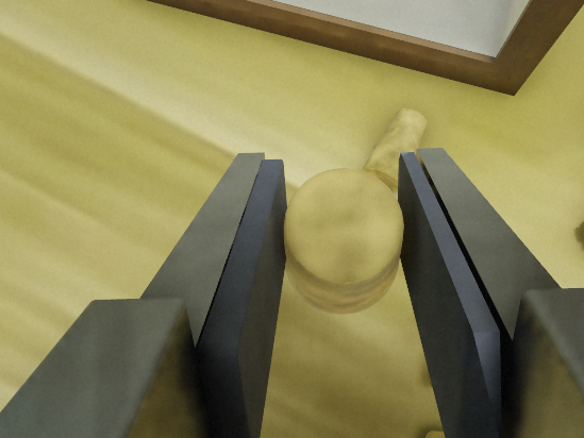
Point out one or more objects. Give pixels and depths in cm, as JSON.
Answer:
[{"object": "light tan cork", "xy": [361, 234], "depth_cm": 5.8}]

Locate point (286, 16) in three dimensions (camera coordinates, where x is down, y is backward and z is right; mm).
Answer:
(-91, -215, -2)

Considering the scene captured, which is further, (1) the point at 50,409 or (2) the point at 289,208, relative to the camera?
(2) the point at 289,208

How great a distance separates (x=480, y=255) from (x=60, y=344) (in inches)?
1.39

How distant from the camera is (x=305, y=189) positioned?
60 mm

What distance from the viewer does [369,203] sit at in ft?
0.19

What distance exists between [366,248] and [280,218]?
0.01 m

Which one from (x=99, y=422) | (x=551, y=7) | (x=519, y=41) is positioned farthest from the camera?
(x=519, y=41)

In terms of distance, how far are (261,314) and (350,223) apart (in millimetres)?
18

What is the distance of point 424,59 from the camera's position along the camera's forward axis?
21.1 cm

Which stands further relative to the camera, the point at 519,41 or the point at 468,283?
the point at 519,41

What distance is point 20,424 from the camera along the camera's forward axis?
25 mm

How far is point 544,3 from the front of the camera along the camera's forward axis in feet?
0.52

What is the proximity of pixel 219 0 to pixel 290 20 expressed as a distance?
34mm

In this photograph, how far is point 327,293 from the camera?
0.07 metres

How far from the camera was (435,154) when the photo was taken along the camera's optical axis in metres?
0.07

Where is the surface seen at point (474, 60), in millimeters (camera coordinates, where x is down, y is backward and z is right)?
(-69, -200, 79)

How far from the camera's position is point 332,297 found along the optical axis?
0.07m
